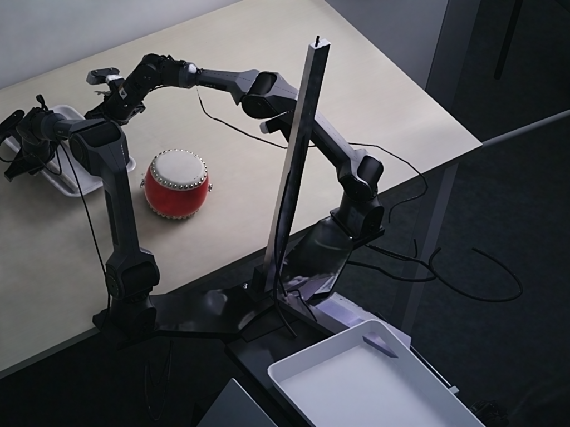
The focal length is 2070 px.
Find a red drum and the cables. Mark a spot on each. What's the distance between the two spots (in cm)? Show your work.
Red drum: at (174, 187), depth ~ 440.8 cm
Cables: at (428, 279), depth ~ 449.4 cm
Gap across the image ~ 58.3 cm
Depth gap = 449.4 - 440.8 = 8.6 cm
Straight-line distance = sqrt(gap across the image**2 + depth gap**2) = sqrt(58.3**2 + 8.6**2) = 58.9 cm
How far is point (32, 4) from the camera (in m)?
4.581
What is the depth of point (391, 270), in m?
5.535
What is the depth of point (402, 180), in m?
4.680
